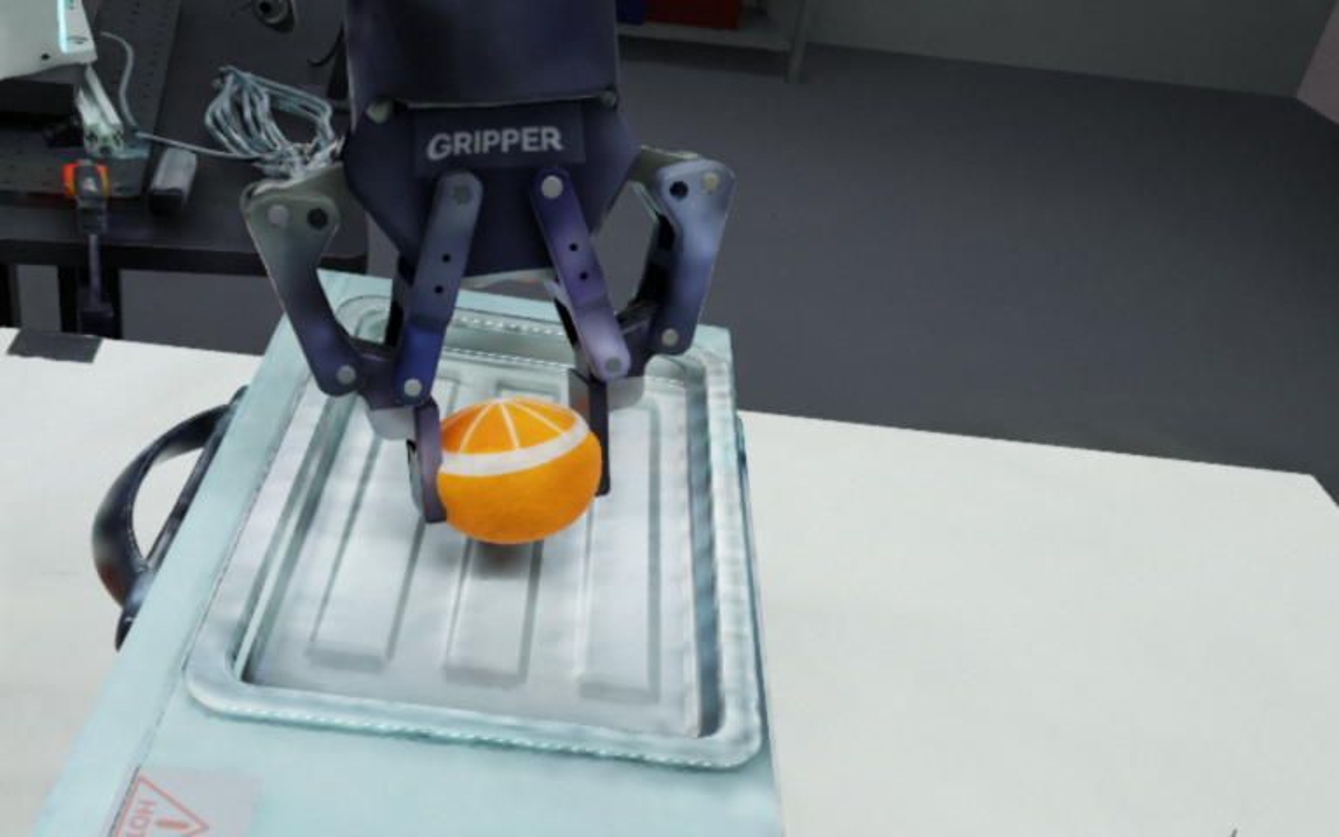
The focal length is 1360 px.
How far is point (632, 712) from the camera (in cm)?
38.4
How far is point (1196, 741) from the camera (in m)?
0.72
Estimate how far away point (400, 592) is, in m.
0.41
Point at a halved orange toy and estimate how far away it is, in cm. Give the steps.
Position in the image: (502, 496)
Edge pixels: (438, 470), (601, 470)
Span in the image = 601 - 438 = 163 px
True span ≈ 4.9 cm
Depth = focal length * true span / span in the image = 1360 * 4.9 / 163 = 40.9 cm
